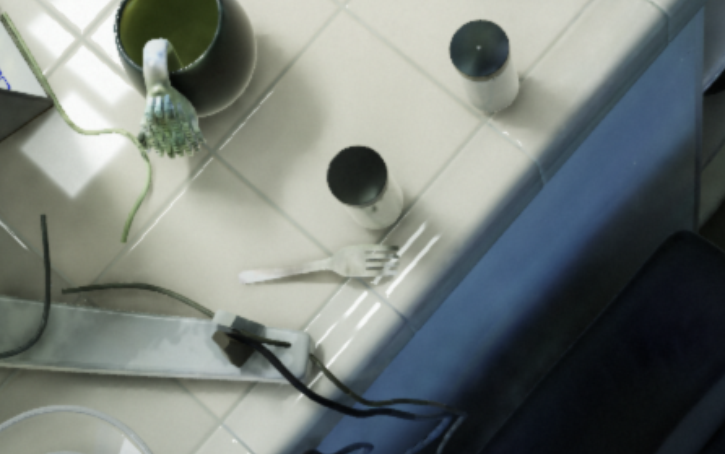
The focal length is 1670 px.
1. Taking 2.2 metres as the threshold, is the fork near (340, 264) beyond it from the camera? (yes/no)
no
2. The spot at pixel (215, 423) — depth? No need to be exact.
1.3 metres
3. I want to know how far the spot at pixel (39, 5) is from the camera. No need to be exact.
1.4 metres
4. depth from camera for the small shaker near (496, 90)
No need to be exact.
1.2 metres
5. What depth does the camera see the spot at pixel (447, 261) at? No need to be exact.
1.3 metres
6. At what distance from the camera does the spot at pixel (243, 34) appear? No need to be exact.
1.3 metres
